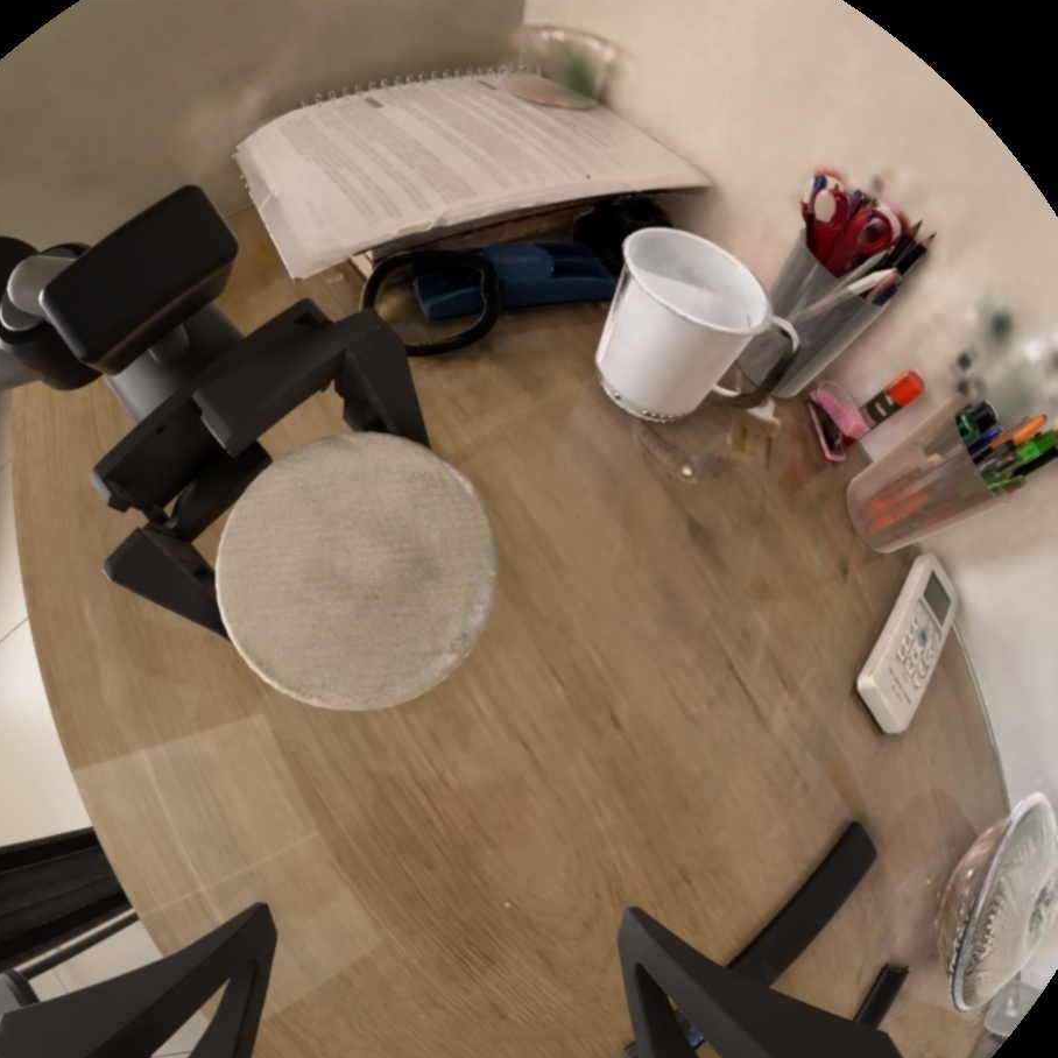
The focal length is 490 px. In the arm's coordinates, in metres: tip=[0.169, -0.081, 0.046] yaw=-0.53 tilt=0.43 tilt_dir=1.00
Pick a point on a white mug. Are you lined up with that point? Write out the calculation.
White mug: at (700, 296)
Going straight down, the gripper lands at: (448, 826)
Offset right in the image ≈ 0.152 m
Offset up in the image ≈ 0.291 m
Image right, in the arm's axes = (cos(yaw), sin(yaw)) = (cos(-0.53), sin(-0.53)) = (0.863, -0.506)
Image up, in the arm's axes = (-sin(yaw), cos(yaw)) = (0.506, 0.863)
Move = offset right · image right + offset up · image up = 0.152 · (0.863, -0.506) + 0.291 · (0.506, 0.863) = (0.278, 0.174) m
New position = tip + move = (0.169, -0.081) + (0.278, 0.174) = (0.447, 0.093) m
Distance to move = √(0.278² + 0.174²) = 0.328 m
Lined up (within 0.02 m)? 0.328 ≥ 0.02, so no
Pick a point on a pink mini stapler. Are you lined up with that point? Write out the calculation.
Pink mini stapler: at (843, 416)
Going straight down, the gripper lands at: (448, 826)
Offset right in the image ≈ 0.271 m
Offset up in the image ≈ 0.238 m
Image right, in the arm's axes = (cos(yaw), sin(yaw)) = (cos(-0.53), sin(-0.53)) = (0.863, -0.506)
Image up, in the arm's axes = (-sin(yaw), cos(yaw)) = (0.506, 0.863)
Move = offset right · image right + offset up · image up = 0.271 · (0.863, -0.506) + 0.238 · (0.506, 0.863) = (0.354, 0.068) m
New position = tip + move = (0.169, -0.081) + (0.354, 0.068) = (0.523, -0.013) m
Distance to move = √(0.354² + 0.068²) = 0.360 m
Lined up (within 0.02 m)? 0.360 ≥ 0.02, so no
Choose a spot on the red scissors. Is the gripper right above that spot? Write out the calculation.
Red scissors: at (851, 253)
Going straight down, the gripper lands at: (448, 826)
Offset right in the image ≈ 0.243 m
Offset up in the image ≈ 0.303 m
Image right, in the arm's axes = (cos(yaw), sin(yaw)) = (cos(-0.53), sin(-0.53)) = (0.863, -0.506)
Image up, in the arm's axes = (-sin(yaw), cos(yaw)) = (0.506, 0.863)
Move = offset right · image right + offset up · image up = 0.243 · (0.863, -0.506) + 0.303 · (0.506, 0.863) = (0.363, 0.139) m
New position = tip + move = (0.169, -0.081) + (0.363, 0.139) = (0.532, 0.058) m
Distance to move = √(0.363² + 0.139²) = 0.389 m
Lined up (within 0.02 m)? 0.389 ≥ 0.02, so no
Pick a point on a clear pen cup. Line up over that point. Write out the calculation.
Clear pen cup: at (893, 494)
Going straight down, the gripper lands at: (448, 826)
Offset right in the image ≈ 0.281 m
Offset up in the image ≈ 0.171 m
Image right, in the arm's axes = (cos(yaw), sin(yaw)) = (cos(-0.53), sin(-0.53)) = (0.863, -0.506)
Image up, in the arm's axes = (-sin(yaw), cos(yaw)) = (0.506, 0.863)
Move = offset right · image right + offset up · image up = 0.281 · (0.863, -0.506) + 0.171 · (0.506, 0.863) = (0.329, 0.005) m
New position = tip + move = (0.169, -0.081) + (0.329, 0.005) = (0.498, -0.076) m
Distance to move = √(0.329² + 0.005²) = 0.329 m
Already lined up (within 0.02 m)? 0.329 ≥ 0.02, so no
